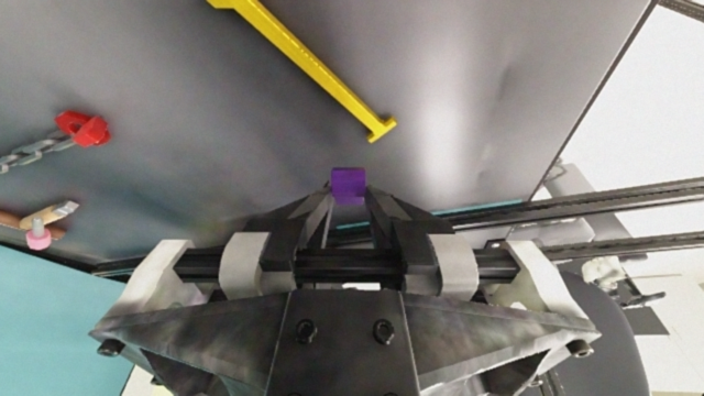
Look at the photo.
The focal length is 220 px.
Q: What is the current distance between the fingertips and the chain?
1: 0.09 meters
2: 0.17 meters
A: 2
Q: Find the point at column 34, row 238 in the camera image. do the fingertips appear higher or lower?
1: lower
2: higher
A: 2
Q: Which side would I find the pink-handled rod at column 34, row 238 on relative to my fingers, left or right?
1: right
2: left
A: 2
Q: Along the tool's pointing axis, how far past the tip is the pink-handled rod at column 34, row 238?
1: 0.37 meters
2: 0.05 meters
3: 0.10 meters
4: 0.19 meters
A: 2
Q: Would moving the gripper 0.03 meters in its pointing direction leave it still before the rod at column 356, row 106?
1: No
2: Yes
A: 1
